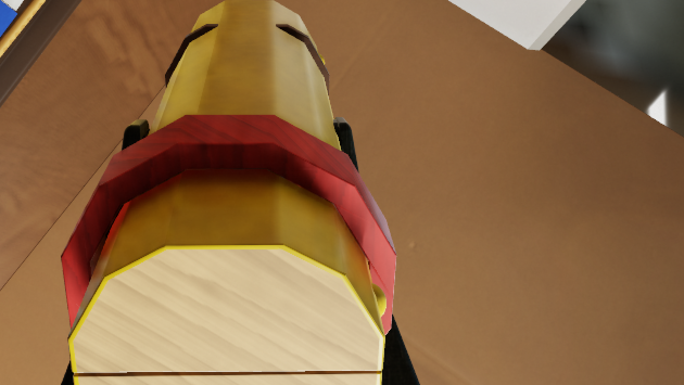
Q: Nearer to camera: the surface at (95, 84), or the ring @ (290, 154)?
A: ring @ (290, 154)
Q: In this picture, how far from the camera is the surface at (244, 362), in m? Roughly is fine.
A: 0.10
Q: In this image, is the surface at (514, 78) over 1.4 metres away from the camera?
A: nope
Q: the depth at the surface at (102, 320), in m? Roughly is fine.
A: 0.10
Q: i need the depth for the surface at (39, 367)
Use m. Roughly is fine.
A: 0.83
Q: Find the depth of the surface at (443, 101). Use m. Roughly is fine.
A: 0.93
